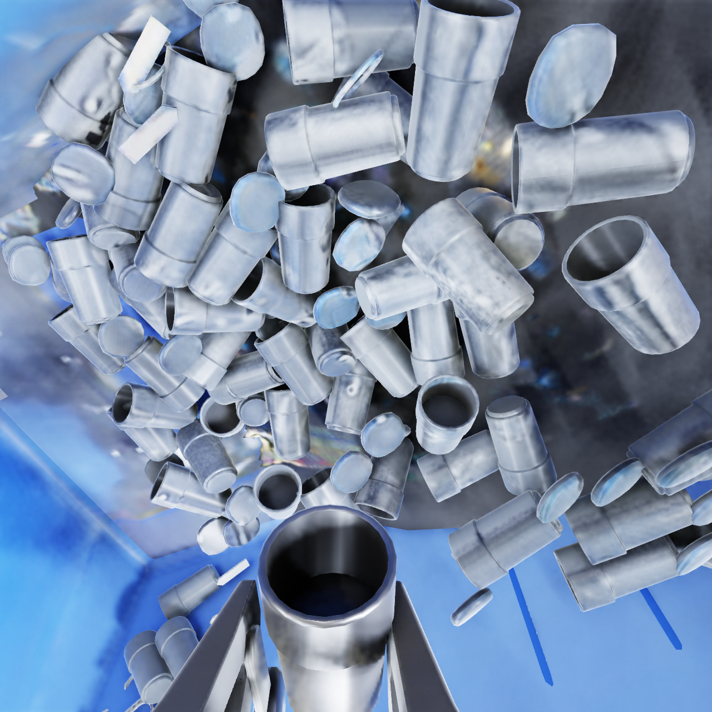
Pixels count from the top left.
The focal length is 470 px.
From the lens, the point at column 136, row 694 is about 13 inches away.
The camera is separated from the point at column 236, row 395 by 10 inches.
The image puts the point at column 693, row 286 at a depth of 9 inches.
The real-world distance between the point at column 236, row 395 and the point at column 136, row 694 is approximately 9 inches.
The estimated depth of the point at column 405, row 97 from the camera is 7 inches.
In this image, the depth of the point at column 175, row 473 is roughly 11 inches.
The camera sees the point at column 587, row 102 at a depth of 5 inches.
